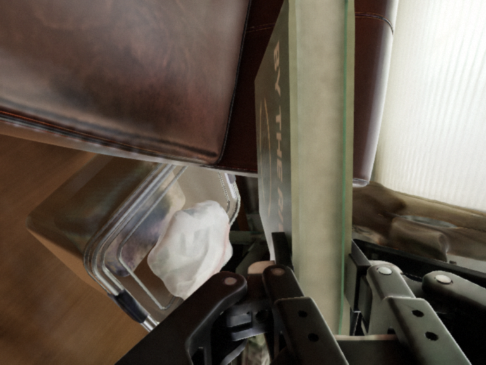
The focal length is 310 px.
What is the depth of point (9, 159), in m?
0.640
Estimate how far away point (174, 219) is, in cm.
61.6
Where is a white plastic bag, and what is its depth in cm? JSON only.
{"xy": [182, 248], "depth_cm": 61.0}
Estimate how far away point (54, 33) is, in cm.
21.7
